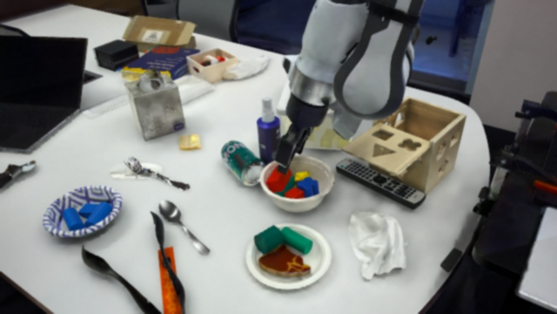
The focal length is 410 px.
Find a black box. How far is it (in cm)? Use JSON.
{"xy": [108, 53], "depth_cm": 148.8}
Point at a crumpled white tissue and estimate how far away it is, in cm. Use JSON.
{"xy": [366, 228], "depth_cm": 79.8}
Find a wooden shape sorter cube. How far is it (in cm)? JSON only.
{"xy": [416, 132], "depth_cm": 97.1}
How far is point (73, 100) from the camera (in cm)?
126.7
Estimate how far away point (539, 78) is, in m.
2.036
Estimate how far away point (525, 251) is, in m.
0.559
